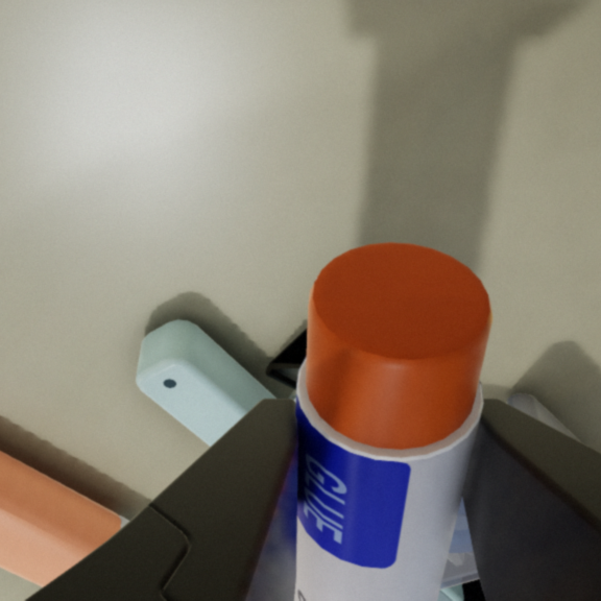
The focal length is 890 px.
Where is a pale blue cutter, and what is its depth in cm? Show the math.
Position in the image: (169, 360)
Edge pixels: (169, 413), (225, 351)
Size in the image = sqrt((225 - 169)**2 + (413 - 351)**2) = 84 px
Actual size ~ 1.6 cm
Distance = focal length * actual size / size in the image = 890 * 1.6 / 84 = 17.0 cm
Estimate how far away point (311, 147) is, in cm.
14.3
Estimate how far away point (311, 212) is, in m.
0.152
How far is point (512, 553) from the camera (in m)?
0.089
